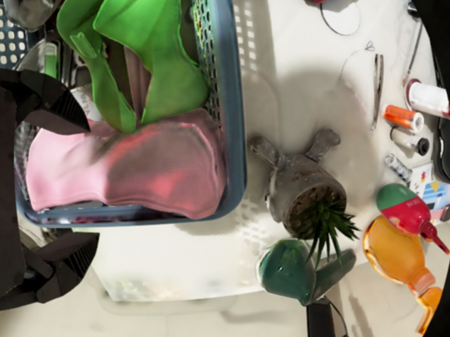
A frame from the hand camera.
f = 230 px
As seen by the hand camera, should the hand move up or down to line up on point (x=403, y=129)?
Up.
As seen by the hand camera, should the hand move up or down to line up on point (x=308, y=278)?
Down.
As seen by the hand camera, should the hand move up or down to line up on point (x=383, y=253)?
Down.
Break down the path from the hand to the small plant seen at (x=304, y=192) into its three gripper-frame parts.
18.2 cm to the right, 0.8 cm down, 1.2 cm forward.
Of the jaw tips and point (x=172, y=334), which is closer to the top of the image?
The jaw tips.
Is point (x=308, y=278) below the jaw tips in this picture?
Yes.
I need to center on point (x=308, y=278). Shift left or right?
Right.
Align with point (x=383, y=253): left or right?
Right.
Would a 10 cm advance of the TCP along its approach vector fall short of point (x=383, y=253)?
No.
